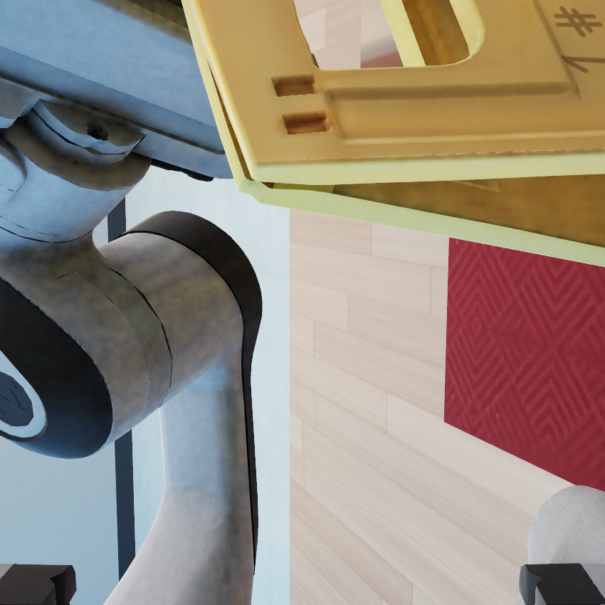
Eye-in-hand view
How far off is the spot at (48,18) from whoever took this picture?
Approx. 0.32 m.
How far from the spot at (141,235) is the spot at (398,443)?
Approx. 1.46 m.
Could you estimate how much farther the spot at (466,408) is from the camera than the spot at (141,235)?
Approx. 1.10 m.
